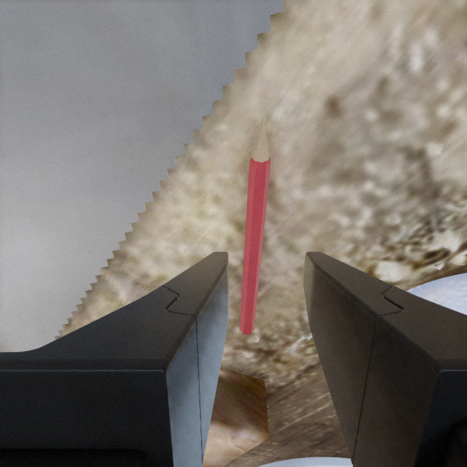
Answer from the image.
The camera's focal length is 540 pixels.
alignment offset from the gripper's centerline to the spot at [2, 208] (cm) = left 7.2, then up 1.1
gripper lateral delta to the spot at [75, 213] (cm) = left 5.2
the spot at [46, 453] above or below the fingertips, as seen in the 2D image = below
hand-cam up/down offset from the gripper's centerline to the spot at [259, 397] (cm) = down 11.2
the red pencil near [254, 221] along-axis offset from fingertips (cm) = 2.3
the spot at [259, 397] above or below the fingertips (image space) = below
